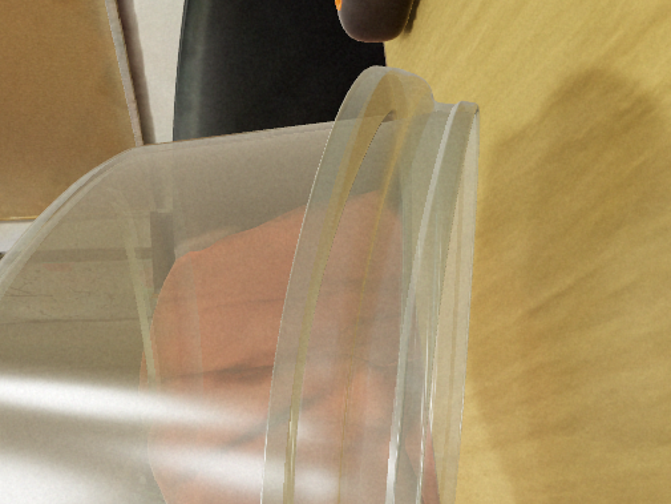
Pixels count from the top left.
Which is at less depth: pixel x=578, y=189 or pixel x=277, y=73? Tell me briefly.
=> Checking pixel x=578, y=189 against pixel x=277, y=73, the one with less depth is pixel x=578, y=189.
the depth at pixel x=237, y=1? Tell me briefly.
=> From where the picture was taken, pixel x=237, y=1 is about 22.1 inches away.
Okay, pixel x=291, y=100 versus pixel x=639, y=366: which one's closer to the camera? Tell me briefly.
=> Of pixel x=639, y=366 and pixel x=291, y=100, the one nearer the lens is pixel x=639, y=366.
What's the camera depth reading for pixel x=129, y=81? Tell me briefly.
=> Pixel x=129, y=81 has a depth from the camera of 70.2 inches.
From the camera, how far is pixel x=263, y=13? Tell me briefly.
=> In camera coordinates, pixel x=263, y=13 has a depth of 22.3 inches.
How far is pixel x=639, y=366 away from pixel x=277, y=73? Tell me briefly.
=> Pixel x=639, y=366 and pixel x=277, y=73 sit about 17.5 inches from each other.
Any idea how far pixel x=237, y=1 is from pixel x=129, y=81? Tell me briefly.
=> Measured point to point, pixel x=237, y=1 and pixel x=129, y=81 are 50.5 inches apart.
